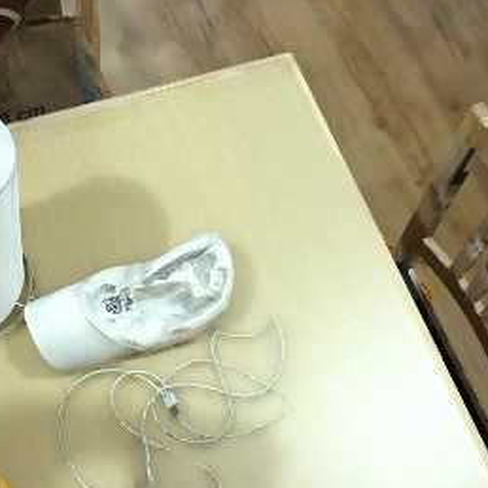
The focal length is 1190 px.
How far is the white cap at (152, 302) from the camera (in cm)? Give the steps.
Actual size ≈ 27.0 cm
Opposite edges: (38, 346), (234, 272)
Size in pixels = √((234 − 38)² + (346 − 272)²) = 210 px
Distance = focal length × actual size / size in pixels = 1190 × 27.0 / 210 = 153.0 cm
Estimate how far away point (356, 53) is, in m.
2.759
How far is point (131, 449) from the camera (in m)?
1.504
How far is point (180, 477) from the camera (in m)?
1.500
